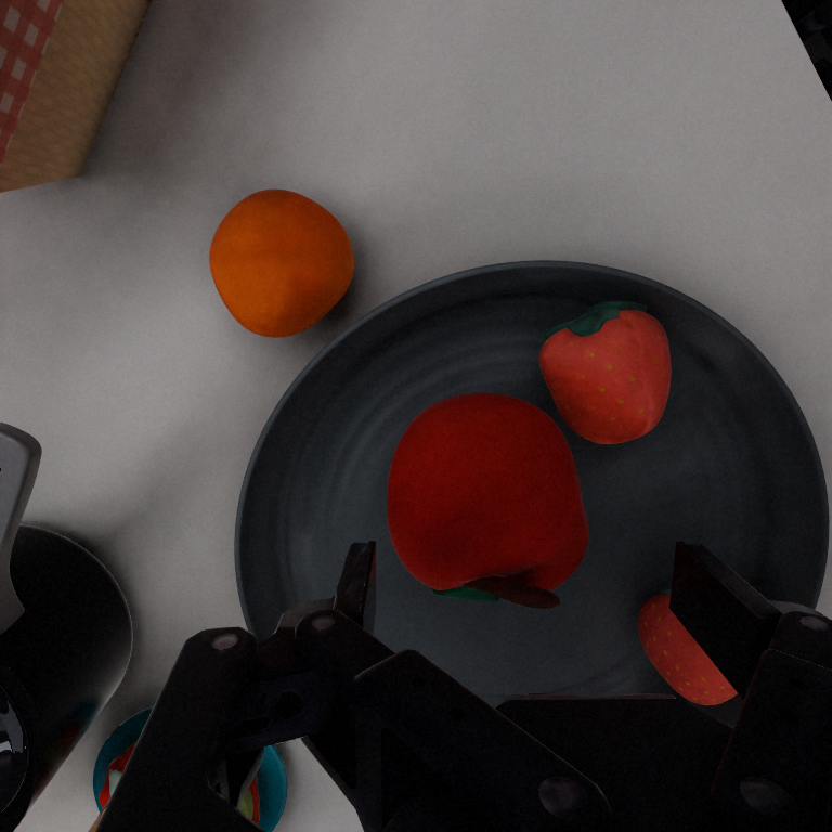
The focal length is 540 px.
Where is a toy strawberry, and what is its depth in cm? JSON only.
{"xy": [627, 345], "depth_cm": 19.3}
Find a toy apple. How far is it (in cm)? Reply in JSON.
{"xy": [491, 455], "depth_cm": 17.8}
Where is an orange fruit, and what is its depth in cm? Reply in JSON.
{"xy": [289, 238], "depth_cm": 19.5}
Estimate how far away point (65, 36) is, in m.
0.179
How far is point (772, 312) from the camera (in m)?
0.244
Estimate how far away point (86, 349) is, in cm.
24.8
